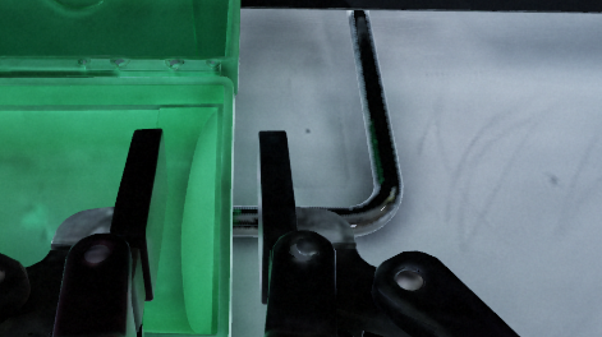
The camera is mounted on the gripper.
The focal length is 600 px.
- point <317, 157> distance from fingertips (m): 0.093
